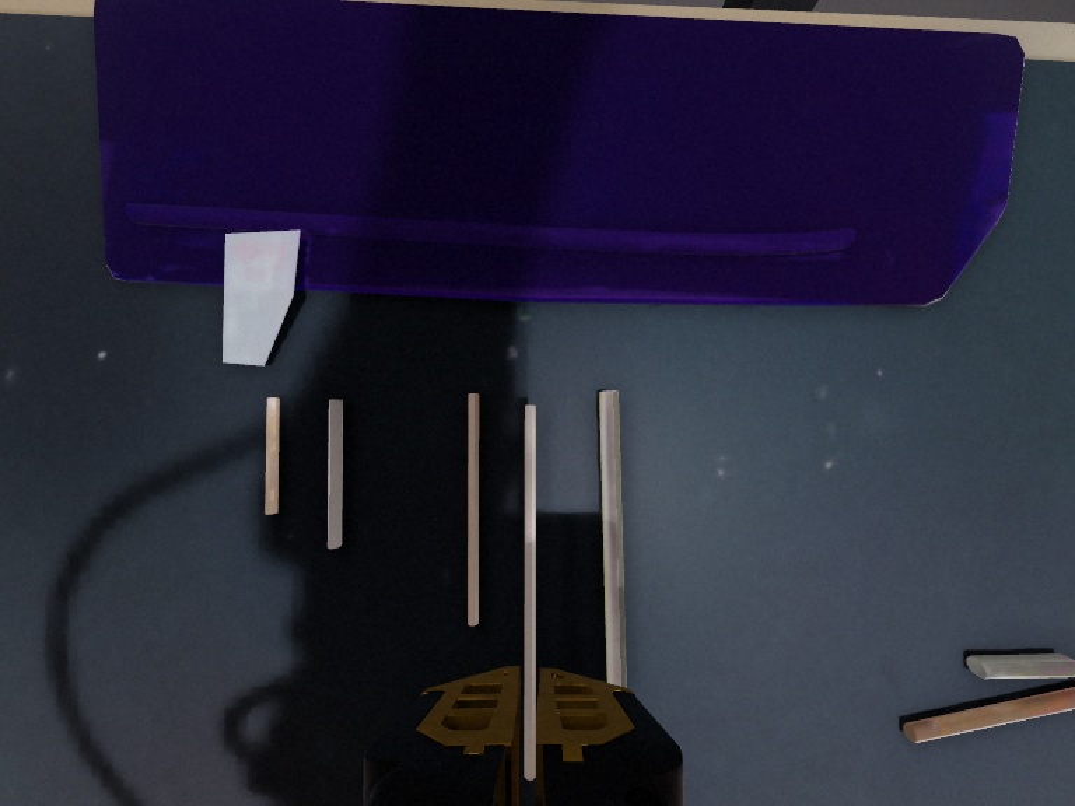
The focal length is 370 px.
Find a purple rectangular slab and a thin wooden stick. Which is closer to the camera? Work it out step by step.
Purple rectangular slab: at (892, 150), depth: about 14.2 cm
Thin wooden stick: at (529, 679), depth: about 12.0 cm
Depths: 12.0 < 14.2
Closer to the camera: thin wooden stick
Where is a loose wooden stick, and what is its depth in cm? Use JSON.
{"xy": [616, 644], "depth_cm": 13.7}
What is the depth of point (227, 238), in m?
0.140
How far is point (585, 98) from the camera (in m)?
0.144
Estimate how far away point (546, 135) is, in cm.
14.5
